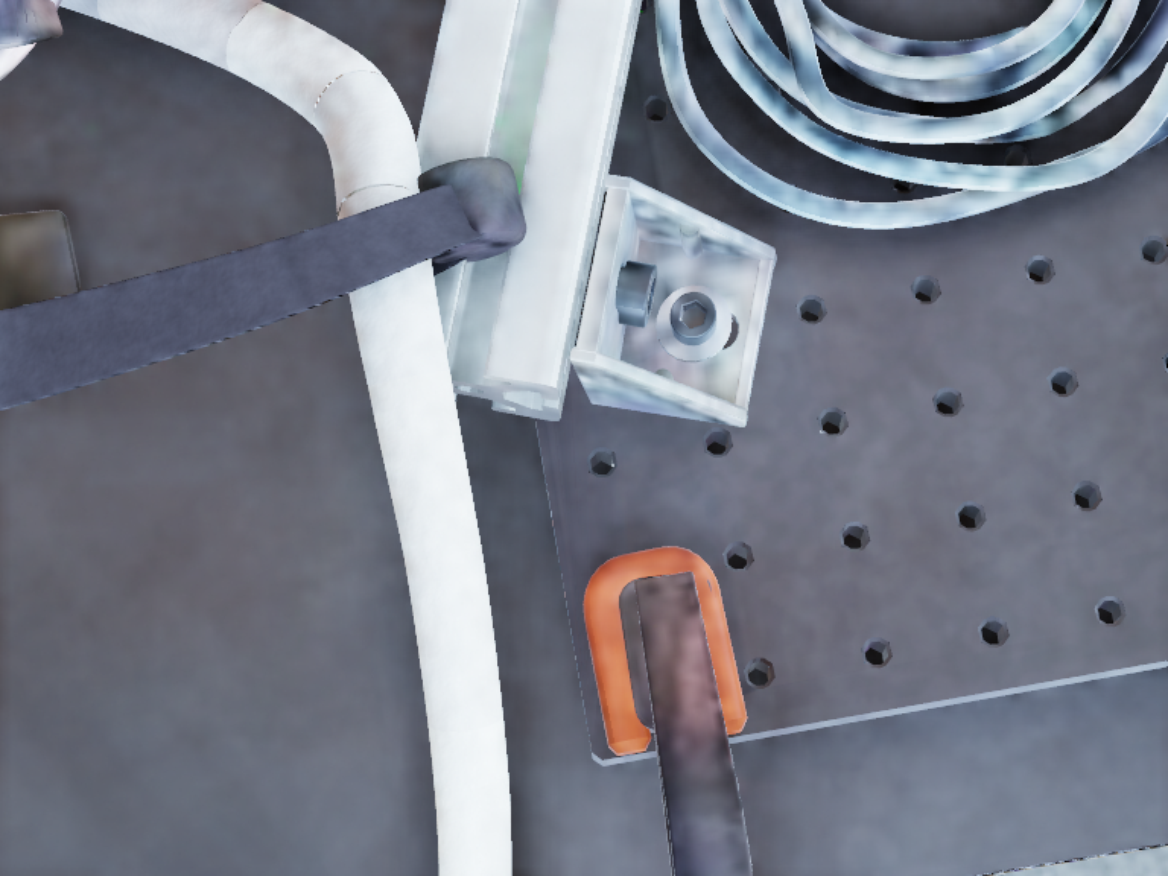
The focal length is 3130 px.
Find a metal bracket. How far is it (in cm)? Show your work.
Pixel: (653, 262)
Opposite edges: (653, 413), (691, 207)
Span in pixels = sqrt((691 - 653)**2 + (413 - 207)**2) = 209 px
Physical span ~ 4.4 cm
Depth = focal length * physical span / span in pixels = 3130 * 4.4 / 209 = 65.9 cm
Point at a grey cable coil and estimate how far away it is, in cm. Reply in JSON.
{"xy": [943, 75], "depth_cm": 67.3}
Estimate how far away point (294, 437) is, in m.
0.690
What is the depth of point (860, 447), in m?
0.674
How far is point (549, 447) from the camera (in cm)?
67.5
